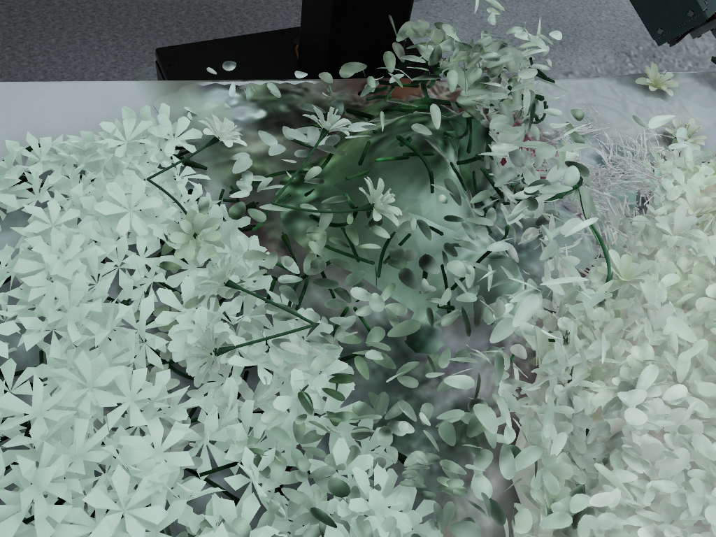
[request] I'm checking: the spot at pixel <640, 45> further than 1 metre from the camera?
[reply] Yes
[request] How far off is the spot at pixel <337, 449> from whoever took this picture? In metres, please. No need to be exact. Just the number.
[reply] 0.33
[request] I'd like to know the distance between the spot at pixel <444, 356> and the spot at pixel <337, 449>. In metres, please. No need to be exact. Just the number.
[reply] 0.07
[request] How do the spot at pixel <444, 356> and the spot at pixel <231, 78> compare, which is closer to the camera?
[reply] spot at pixel <444, 356>
